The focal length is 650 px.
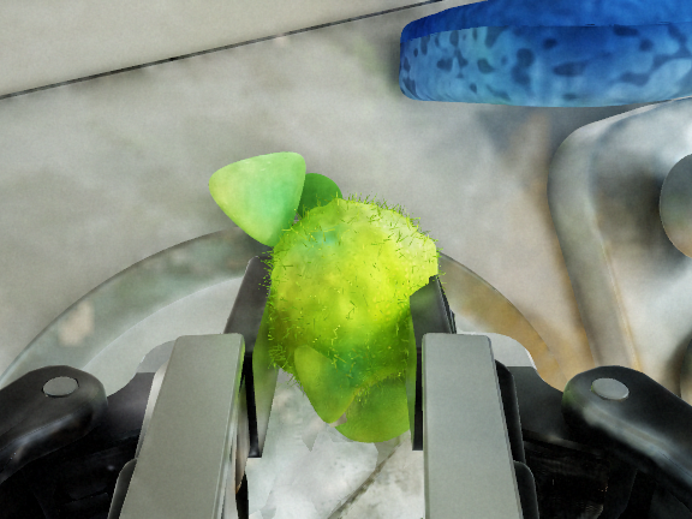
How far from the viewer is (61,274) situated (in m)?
0.143

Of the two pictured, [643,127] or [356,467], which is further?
[643,127]

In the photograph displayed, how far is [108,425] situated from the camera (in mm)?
93

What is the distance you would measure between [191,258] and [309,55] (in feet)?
0.188

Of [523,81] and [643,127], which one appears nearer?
[523,81]

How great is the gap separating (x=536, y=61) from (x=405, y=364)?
60mm

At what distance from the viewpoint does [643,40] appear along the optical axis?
11.1 cm

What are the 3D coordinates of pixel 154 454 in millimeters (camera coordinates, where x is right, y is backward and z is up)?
(-21, -70, -21)

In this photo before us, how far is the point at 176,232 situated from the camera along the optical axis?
150 millimetres

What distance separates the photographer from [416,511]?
13.8cm

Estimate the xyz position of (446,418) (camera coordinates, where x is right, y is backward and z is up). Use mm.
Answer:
(12, -75, -18)

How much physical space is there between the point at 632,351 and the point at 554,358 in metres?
0.020

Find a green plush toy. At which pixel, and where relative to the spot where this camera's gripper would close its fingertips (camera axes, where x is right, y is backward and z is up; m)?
[362,276], offset (0.003, 0.030, 0.005)

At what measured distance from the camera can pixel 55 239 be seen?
0.143 meters

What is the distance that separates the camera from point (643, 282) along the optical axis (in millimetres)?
167

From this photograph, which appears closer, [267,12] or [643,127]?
[267,12]

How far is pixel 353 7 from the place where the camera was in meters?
0.155

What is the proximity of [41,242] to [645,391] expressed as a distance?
122mm
